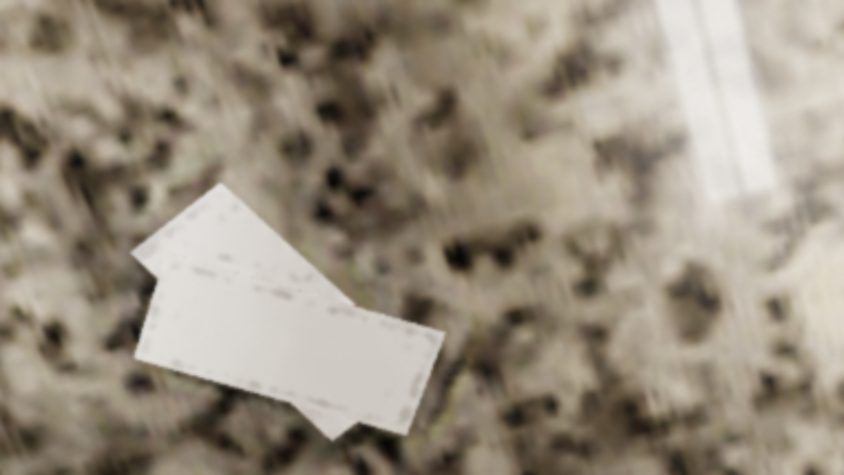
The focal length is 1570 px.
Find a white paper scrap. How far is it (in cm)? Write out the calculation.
Pixel: (370, 385)
Endpoints: (150, 305), (426, 384)
Size in the image = √((426 - 150)² + (384 - 305)²) = 287 px
Actual size ≈ 2.6 cm
Depth = focal length × actual size / size in the image = 1570 × 2.6 / 287 = 14.2 cm
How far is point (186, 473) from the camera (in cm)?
14.8
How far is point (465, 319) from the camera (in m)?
0.143
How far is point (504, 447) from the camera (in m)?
0.148
